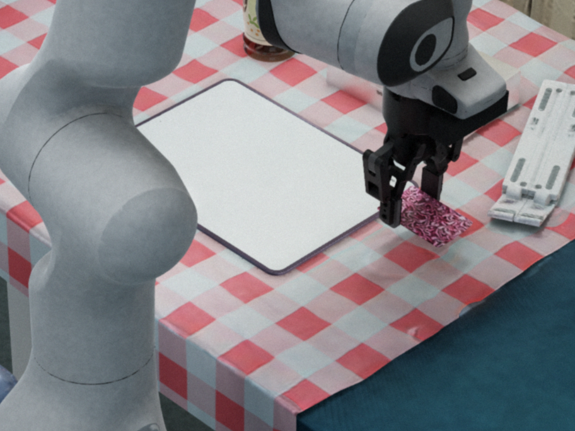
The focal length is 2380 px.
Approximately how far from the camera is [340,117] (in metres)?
2.69

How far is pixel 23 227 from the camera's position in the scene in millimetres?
2508

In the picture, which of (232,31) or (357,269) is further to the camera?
(232,31)

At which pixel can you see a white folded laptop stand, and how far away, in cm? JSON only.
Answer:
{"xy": [524, 193], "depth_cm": 256.8}

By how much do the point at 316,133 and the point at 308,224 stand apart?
16.9 centimetres

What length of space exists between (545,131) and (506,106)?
0.28m

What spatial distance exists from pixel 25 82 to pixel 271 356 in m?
0.49

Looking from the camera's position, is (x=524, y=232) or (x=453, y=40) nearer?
(x=453, y=40)

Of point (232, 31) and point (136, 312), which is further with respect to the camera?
point (232, 31)

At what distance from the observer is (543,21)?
3112 millimetres

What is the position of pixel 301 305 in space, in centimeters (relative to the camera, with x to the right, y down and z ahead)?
(1.4, 9.1, 241.8)

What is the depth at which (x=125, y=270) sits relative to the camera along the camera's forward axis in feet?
6.33

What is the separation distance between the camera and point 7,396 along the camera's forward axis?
7.038 feet

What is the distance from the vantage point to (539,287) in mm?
2454

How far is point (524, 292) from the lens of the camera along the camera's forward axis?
96.32 inches

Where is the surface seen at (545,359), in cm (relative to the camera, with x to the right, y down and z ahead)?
(25.7, 14.3, 236.2)

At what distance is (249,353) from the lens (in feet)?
7.71

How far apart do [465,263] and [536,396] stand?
0.21m
